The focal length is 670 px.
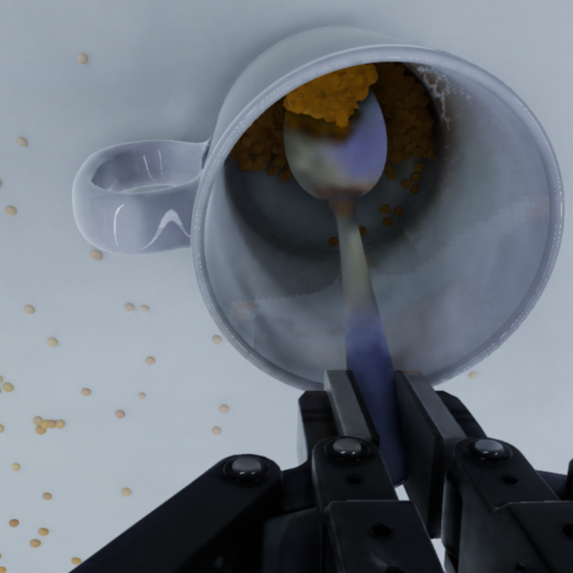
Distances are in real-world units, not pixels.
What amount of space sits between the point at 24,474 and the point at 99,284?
0.11 m

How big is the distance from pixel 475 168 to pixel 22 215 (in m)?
0.17

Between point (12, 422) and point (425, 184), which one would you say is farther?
point (12, 422)

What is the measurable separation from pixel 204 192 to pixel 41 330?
0.510 ft

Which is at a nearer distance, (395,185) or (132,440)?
(395,185)

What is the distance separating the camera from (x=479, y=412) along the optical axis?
0.30 metres

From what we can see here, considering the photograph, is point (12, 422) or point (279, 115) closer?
point (279, 115)

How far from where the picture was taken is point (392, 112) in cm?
23.6

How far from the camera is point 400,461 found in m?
0.15

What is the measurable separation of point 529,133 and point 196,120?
13.0 centimetres

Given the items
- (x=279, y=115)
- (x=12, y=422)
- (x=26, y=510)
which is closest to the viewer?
(x=279, y=115)

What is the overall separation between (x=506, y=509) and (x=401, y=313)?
0.375 ft

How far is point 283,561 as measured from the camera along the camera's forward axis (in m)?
0.11

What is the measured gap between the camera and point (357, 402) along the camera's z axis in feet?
0.47

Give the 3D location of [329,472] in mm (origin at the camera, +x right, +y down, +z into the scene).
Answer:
(7, 31, 111)

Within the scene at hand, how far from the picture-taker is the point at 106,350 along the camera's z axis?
282 mm

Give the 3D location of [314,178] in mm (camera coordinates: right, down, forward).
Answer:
(8, -34, 211)

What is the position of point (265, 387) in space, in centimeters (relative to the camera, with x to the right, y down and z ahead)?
(-0.9, 4.5, 29.4)

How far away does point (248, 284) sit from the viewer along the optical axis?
0.666ft

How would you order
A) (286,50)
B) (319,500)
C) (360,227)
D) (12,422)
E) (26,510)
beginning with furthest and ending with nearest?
(26,510)
(12,422)
(360,227)
(286,50)
(319,500)

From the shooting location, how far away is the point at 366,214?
25.6 centimetres

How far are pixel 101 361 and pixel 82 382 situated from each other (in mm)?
14

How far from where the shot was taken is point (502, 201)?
0.627 feet
